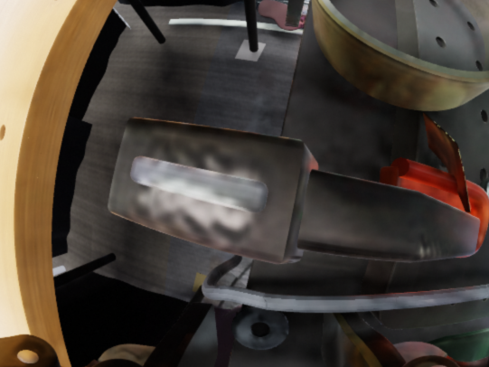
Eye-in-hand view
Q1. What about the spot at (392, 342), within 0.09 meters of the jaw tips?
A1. Yes

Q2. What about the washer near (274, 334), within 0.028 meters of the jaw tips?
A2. Yes

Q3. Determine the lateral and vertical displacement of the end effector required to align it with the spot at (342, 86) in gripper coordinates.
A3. 0.027 meters to the right, 0.084 meters up

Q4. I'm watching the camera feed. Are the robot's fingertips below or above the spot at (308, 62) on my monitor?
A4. Below

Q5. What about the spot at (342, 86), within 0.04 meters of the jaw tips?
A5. No

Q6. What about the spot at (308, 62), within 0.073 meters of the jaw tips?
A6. No

